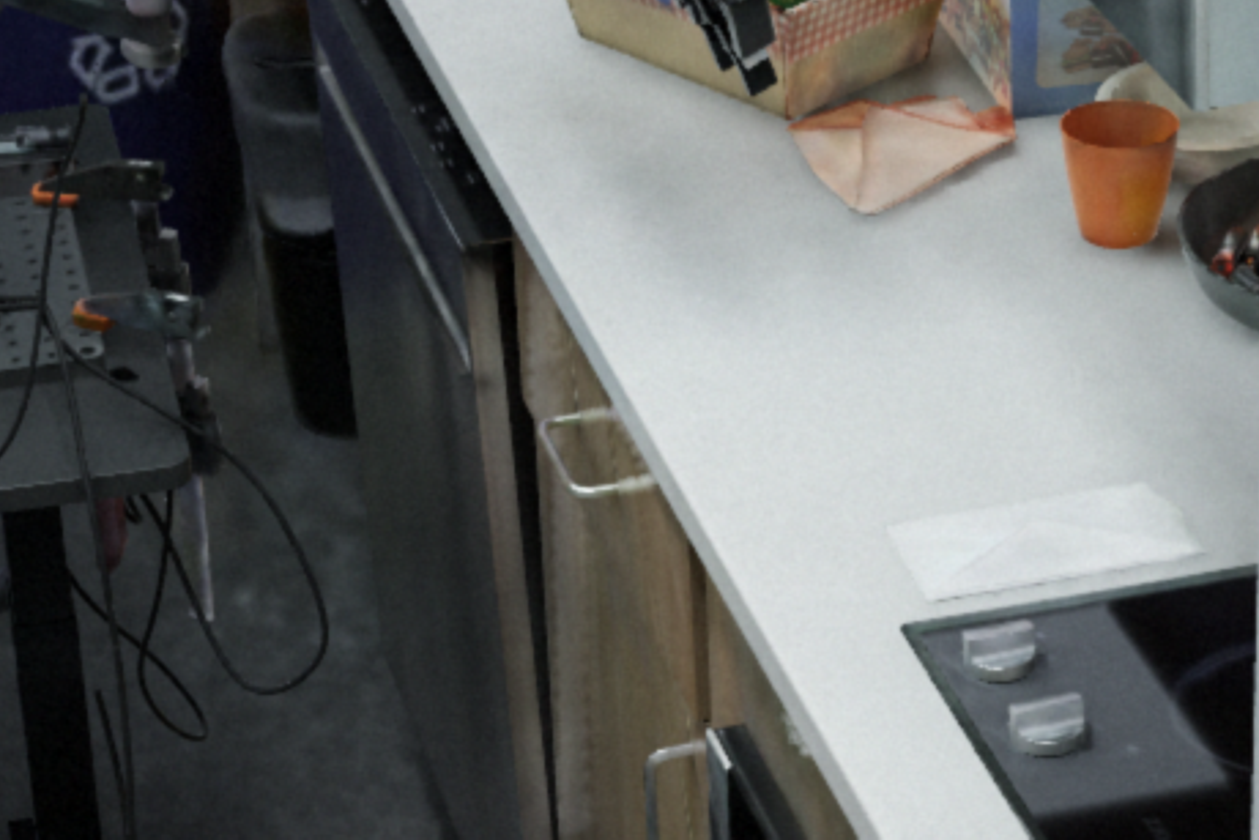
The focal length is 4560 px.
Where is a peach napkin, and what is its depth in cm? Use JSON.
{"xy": [893, 143], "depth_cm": 316.2}
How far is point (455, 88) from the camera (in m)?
3.321
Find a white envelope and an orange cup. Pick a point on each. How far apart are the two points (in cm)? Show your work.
White envelope: at (956, 565), depth: about 265.2 cm
Orange cup: at (1098, 165), depth: about 297.0 cm
Gap in the image plane: about 26.5 cm
Depth gap = 297.0 - 265.2 = 31.8 cm
Distance = sqrt(gap in the image plane^2 + depth gap^2) = sqrt(26.5^2 + 31.8^2) = 41.4 cm
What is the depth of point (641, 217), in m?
3.105
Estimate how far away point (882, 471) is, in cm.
276.2
